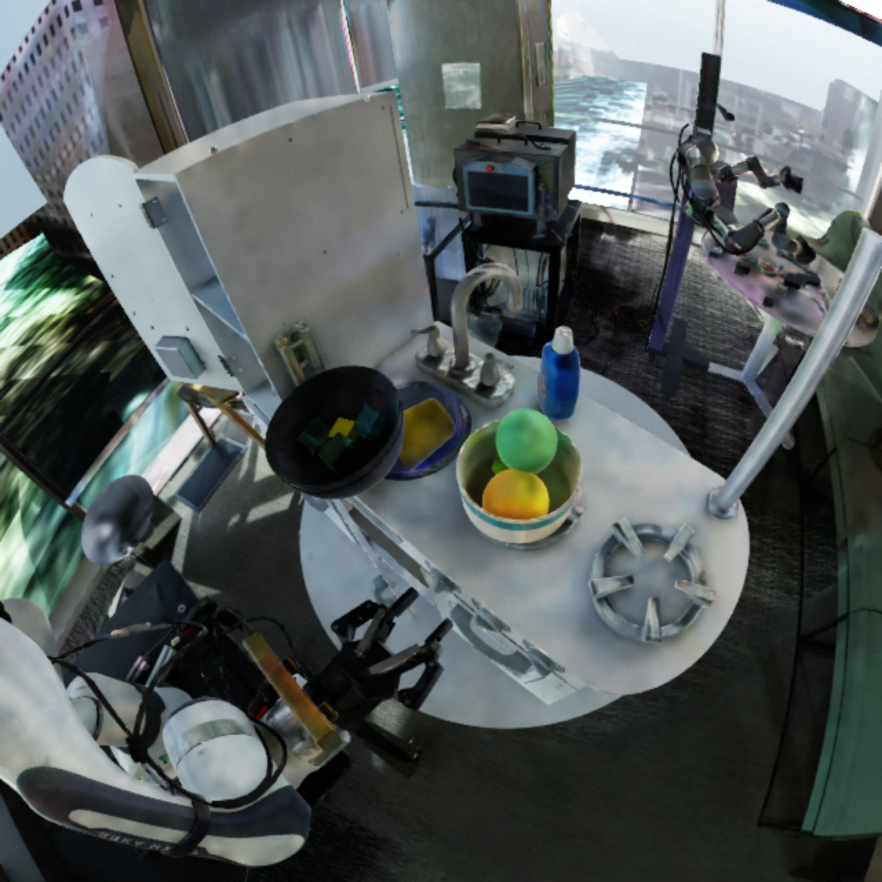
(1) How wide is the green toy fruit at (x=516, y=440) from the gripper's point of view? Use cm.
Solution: Probably around 5.8 centimeters.
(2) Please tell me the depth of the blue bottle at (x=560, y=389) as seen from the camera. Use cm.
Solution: 50.4 centimeters from the camera.
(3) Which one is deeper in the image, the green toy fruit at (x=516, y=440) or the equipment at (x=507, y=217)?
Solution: The equipment is further.
